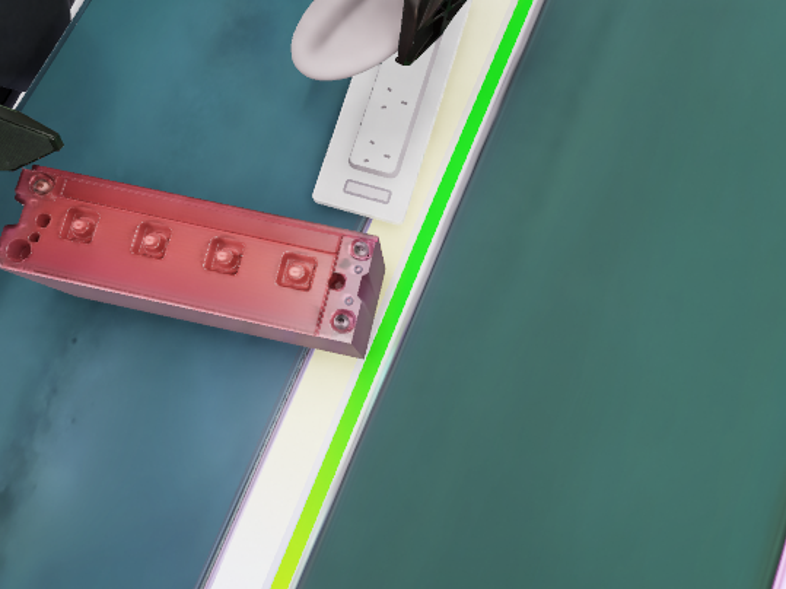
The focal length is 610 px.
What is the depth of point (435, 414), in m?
0.340
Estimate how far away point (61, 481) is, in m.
0.335
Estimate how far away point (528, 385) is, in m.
0.342
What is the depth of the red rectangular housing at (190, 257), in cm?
29.1
